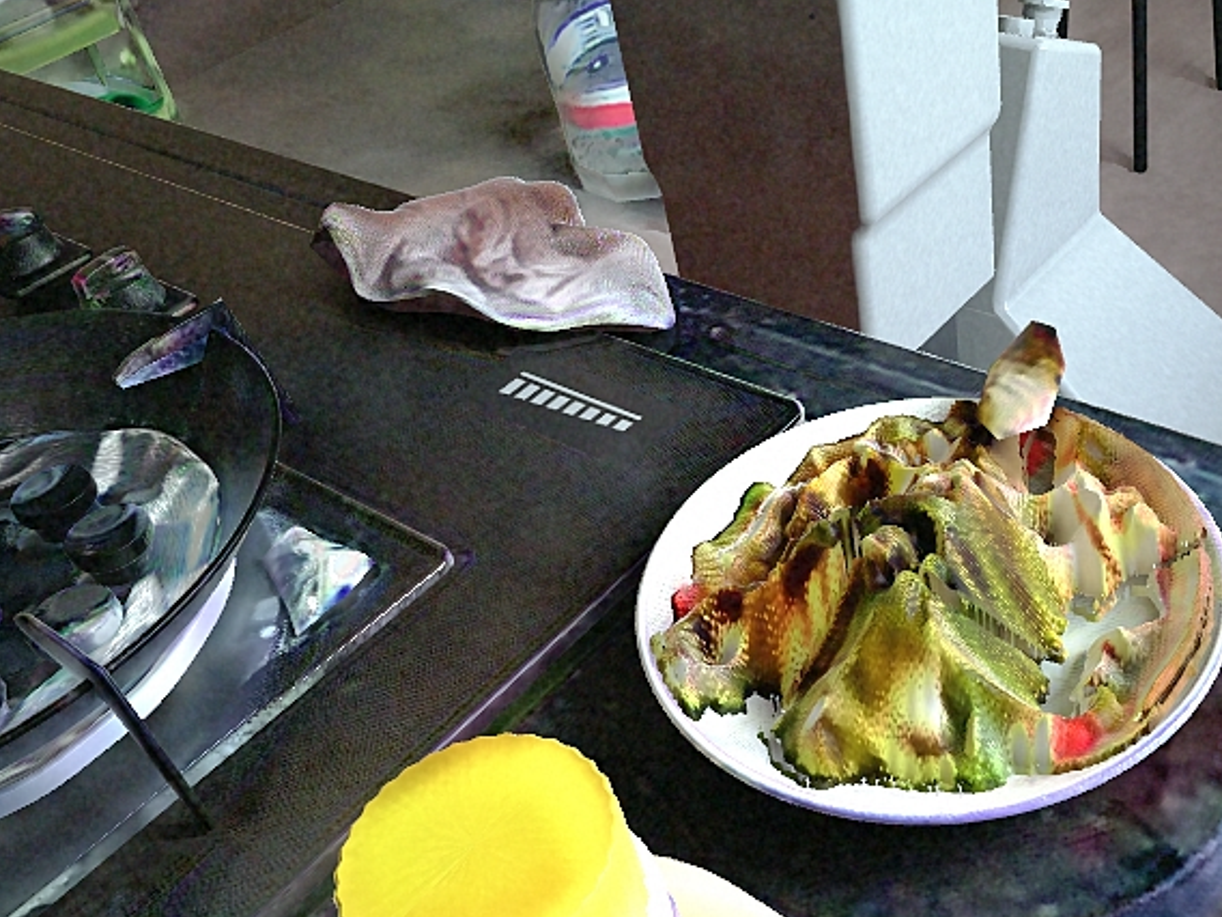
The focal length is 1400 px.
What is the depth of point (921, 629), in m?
0.369
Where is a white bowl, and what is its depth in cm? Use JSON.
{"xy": [754, 474], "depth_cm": 46.5}
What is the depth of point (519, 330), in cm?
57.5
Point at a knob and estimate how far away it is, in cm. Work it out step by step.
Location: (11, 235)
Opposite edges: (5, 209), (29, 273)
Span in the image = √((29 - 5)² + (273 - 209)²) = 68 px
Physical span ≈ 3.2 cm
Distance from the camera = focal length · physical span / span in the image = 1400 · 3.2 / 68 = 65.9 cm
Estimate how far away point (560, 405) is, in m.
0.535
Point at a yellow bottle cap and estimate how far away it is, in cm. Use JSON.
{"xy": [446, 903], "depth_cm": 13.3}
